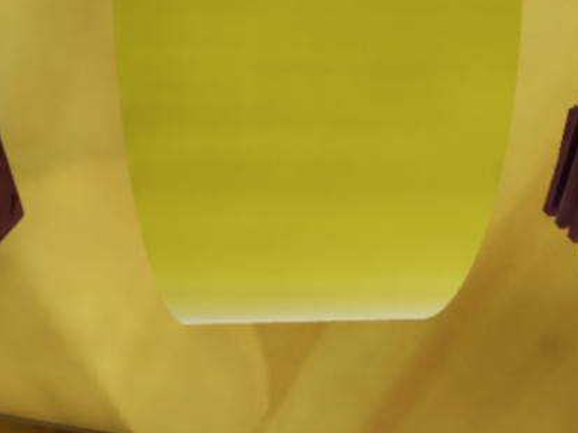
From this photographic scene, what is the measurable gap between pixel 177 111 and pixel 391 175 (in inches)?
1.17

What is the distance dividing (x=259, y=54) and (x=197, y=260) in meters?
0.033

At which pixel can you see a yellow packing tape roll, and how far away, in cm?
(311, 83), 5.8 cm

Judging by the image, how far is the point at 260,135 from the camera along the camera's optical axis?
0.060 m

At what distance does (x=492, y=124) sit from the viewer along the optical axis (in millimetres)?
61

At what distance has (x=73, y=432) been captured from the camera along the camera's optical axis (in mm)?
235

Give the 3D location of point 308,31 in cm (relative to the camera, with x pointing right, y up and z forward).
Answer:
(0.2, 2.3, 5.6)

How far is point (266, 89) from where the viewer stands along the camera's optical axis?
58mm

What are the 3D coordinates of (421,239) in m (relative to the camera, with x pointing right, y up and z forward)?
(0.020, -0.003, 0.071)

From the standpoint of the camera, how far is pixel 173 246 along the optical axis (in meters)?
0.070

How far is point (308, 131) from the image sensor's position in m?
0.060

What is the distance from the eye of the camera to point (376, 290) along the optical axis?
0.264 feet

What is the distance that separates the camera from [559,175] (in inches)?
3.09

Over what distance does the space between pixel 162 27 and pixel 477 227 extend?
52mm

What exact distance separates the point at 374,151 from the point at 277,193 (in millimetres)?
14
